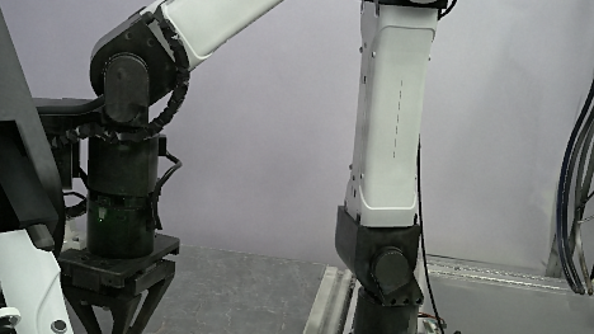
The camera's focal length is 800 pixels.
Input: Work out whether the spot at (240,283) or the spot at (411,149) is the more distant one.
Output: spot at (240,283)
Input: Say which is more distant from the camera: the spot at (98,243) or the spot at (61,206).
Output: spot at (98,243)
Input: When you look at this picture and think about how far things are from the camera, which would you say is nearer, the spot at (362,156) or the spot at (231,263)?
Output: spot at (362,156)
